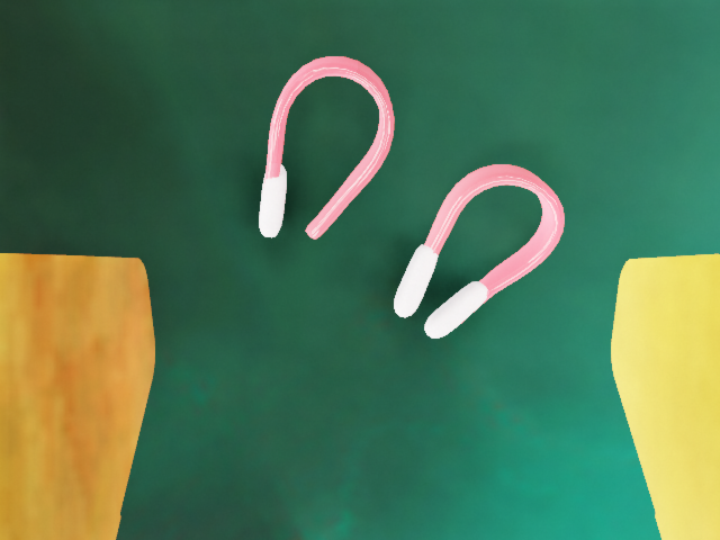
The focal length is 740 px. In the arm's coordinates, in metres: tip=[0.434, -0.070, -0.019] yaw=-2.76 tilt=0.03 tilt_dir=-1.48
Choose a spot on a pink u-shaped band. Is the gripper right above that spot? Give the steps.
Pink u-shaped band: at (435, 242)
Where the gripper would land: (372, 175)
Error right in the picture ≈ 0.012 m
Error up in the picture ≈ -0.012 m
Picture right, in the arm's axes = (cos(yaw), sin(yaw)) = (cos(-2.76), sin(-2.76)) = (-0.928, -0.372)
Picture up, in the arm's axes = (-sin(yaw), cos(yaw)) = (0.372, -0.928)
Move = error right · picture right + error up · picture up = 0.012 · (-0.928, -0.372) + (-0.012) · (0.372, -0.928) = (-0.016, 0.007) m
Goal = tip + move = (0.434, -0.070) + (-0.016, 0.007) = (0.418, -0.063) m
Distance to move = √((-0.016)² + 0.007²) = 0.017 m
Lined up (within 0.02 m)? 0.017 < 0.02, so yes
